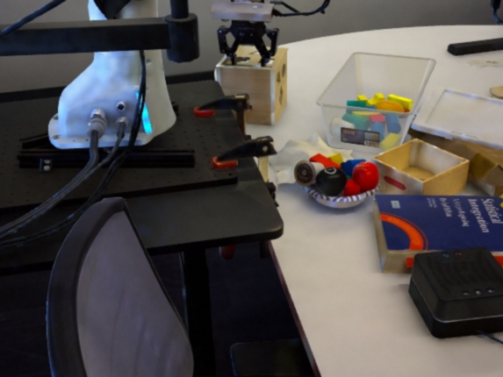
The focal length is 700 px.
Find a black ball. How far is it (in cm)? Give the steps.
Pixel: (327, 183)
Edges: (320, 170), (342, 191)
Span in pixels = √((342 - 320)² + (191 - 170)²) = 30 px
Actual span ≈ 5.7 cm
Depth = focal length · actual span / span in pixels = 700 · 5.7 / 30 = 133.0 cm
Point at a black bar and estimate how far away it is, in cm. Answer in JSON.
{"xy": [494, 43], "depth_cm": 199.1}
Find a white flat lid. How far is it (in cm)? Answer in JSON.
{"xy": [441, 114], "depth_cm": 153.2}
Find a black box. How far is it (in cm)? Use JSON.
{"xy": [452, 276], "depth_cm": 102.5}
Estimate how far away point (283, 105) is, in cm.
172.6
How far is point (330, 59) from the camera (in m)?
2.019
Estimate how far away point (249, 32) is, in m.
1.575
